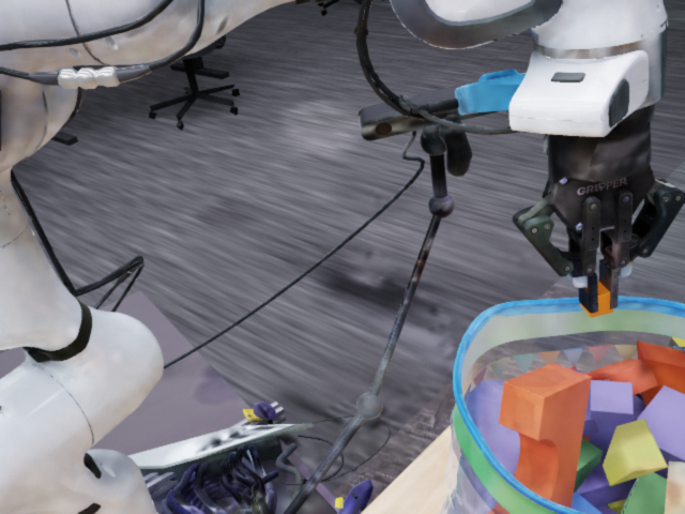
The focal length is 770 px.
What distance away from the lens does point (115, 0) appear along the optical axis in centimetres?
51.0

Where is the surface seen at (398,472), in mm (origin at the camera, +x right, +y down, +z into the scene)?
(163, 626, 2226)

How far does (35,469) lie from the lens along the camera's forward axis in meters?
0.714

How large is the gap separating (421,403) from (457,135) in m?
1.679

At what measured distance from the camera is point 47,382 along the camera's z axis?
741 mm

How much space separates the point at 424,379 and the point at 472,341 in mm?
1880

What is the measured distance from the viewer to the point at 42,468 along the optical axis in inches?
28.29

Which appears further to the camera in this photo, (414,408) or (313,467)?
(414,408)

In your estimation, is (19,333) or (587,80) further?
(19,333)

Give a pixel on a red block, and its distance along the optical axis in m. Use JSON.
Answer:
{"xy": [545, 433], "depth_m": 0.590}

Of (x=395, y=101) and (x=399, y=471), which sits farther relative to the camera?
(x=399, y=471)

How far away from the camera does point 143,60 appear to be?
0.554 meters

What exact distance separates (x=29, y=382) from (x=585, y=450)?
0.537 meters

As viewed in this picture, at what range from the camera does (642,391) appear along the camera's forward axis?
742 millimetres

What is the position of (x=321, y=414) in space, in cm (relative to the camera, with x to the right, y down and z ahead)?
(-6.7, 51.0, 247.8)

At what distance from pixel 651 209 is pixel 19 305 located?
0.543m

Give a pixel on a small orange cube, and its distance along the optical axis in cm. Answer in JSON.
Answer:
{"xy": [604, 295], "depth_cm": 61.2}

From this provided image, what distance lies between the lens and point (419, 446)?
2.303 meters

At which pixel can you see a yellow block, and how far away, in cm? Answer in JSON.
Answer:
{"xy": [640, 455], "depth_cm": 63.7}

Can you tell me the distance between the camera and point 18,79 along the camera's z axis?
1.850 ft
